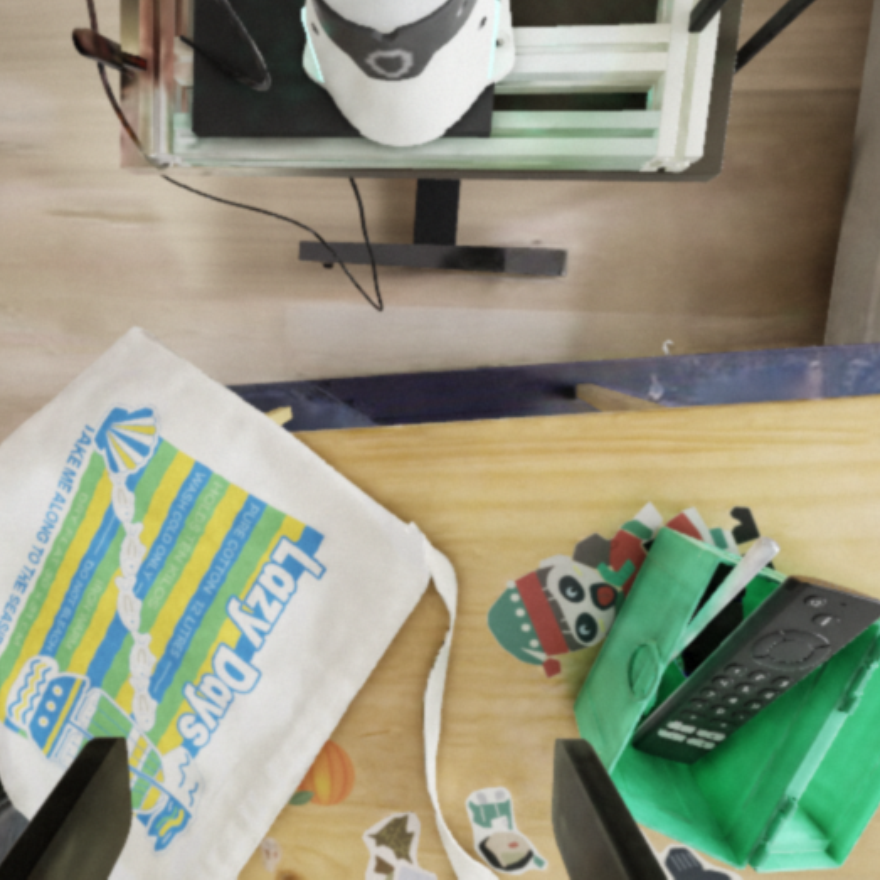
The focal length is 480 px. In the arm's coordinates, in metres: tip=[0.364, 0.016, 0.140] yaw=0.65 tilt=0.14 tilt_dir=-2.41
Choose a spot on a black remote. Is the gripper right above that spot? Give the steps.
Black remote: pixel (758, 673)
Where the gripper would land: (406, 489)
Gap right in the picture: about 0.171 m
Gap up in the picture: about -0.065 m
Picture right, in the arm's axes = (cos(yaw), sin(yaw)) = (cos(0.65), sin(0.65)) = (0.796, 0.605)
Picture up, in the arm's axes = (-sin(yaw), cos(yaw)) = (-0.605, 0.796)
Move = gap right * picture right + gap up * picture up = 0.171 * (0.796, 0.605) + (-0.065) * (-0.605, 0.796) = (0.175, 0.052) m
Goal = tip + move = (0.364, 0.016) + (0.175, 0.052) = (0.539, 0.068) m
Distance to move = sqrt(0.175^2 + 0.052^2) = 0.183 m
Lined up (within 0.02 m)? 0.183 >= 0.02, so no
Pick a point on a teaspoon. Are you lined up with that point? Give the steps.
Teaspoon: pixel (741, 579)
Where the gripper would land: (406, 489)
Gap right in the picture: about 0.155 m
Gap up in the picture: about -0.015 m
Picture right, in the arm's axes = (cos(yaw), sin(yaw)) = (cos(0.65), sin(0.65)) = (0.796, 0.605)
Picture up, in the arm's axes = (-sin(yaw), cos(yaw)) = (-0.605, 0.796)
Move = gap right * picture right + gap up * picture up = 0.155 * (0.796, 0.605) + (-0.015) * (-0.605, 0.796) = (0.132, 0.082) m
Goal = tip + move = (0.364, 0.016) + (0.132, 0.082) = (0.496, 0.098) m
Distance to move = sqrt(0.132^2 + 0.082^2) = 0.155 m
Lined up (within 0.02 m)? 0.155 >= 0.02, so no
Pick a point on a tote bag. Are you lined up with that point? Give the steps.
Tote bag: pixel (192, 598)
Where the gripper would land: (406, 489)
Gap right in the picture: about -0.140 m
Gap up in the picture: about -0.078 m
Picture right, in the arm's axes = (cos(yaw), sin(yaw)) = (cos(0.65), sin(0.65)) = (0.796, 0.605)
Picture up, in the arm's axes = (-sin(yaw), cos(yaw)) = (-0.605, 0.796)
Move = gap right * picture right + gap up * picture up = -0.140 * (0.796, 0.605) + (-0.078) * (-0.605, 0.796) = (-0.064, -0.147) m
Goal = tip + move = (0.364, 0.016) + (-0.064, -0.147) = (0.300, -0.131) m
Distance to move = sqrt((-0.064)^2 + (-0.147)^2) = 0.160 m
Lined up (within 0.02 m)? 0.160 >= 0.02, so no
